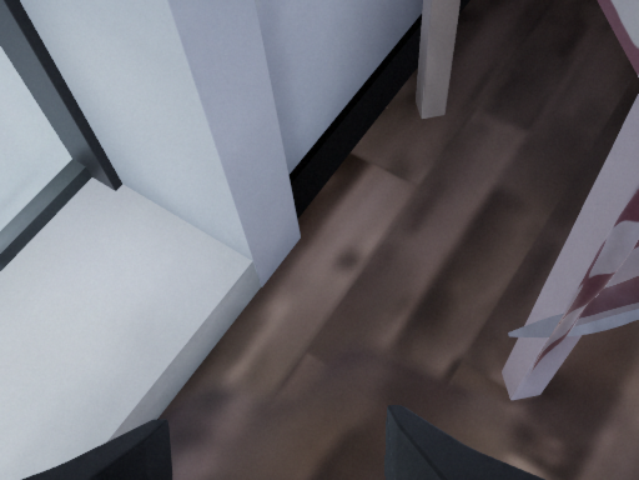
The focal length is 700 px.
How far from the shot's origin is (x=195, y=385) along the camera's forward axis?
3.336 feet

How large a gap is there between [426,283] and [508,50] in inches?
19.94

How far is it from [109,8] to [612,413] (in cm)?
80.7

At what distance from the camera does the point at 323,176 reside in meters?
1.153

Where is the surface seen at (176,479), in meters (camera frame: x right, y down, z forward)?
(-0.195, 0.326, 0.953)

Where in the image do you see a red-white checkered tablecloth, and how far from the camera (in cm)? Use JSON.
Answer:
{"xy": [599, 286], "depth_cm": 49.6}

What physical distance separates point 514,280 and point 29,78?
746mm

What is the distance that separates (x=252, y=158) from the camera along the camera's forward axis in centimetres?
86.3

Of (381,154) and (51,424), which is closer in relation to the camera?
(51,424)

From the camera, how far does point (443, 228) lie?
111.6 centimetres

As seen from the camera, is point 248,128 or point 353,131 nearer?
point 248,128

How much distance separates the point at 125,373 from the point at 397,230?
468 mm

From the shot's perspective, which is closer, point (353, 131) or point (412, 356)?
point (412, 356)

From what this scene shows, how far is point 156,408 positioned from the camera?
38.45 inches

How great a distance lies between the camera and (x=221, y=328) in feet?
3.394

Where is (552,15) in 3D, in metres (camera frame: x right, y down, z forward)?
(0.442, -0.426, 1.328)

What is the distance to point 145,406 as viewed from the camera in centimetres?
94.5

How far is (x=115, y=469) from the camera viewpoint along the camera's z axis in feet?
0.313
